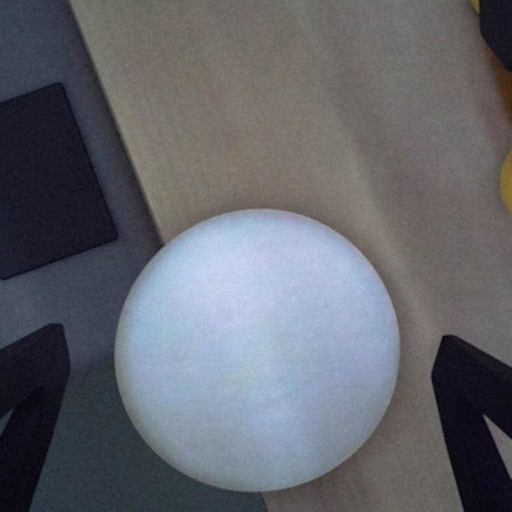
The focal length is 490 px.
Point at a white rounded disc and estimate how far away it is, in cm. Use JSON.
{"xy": [292, 335], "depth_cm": 10.5}
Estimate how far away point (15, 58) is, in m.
0.578
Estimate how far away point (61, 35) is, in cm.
58.3
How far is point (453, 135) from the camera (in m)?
0.142
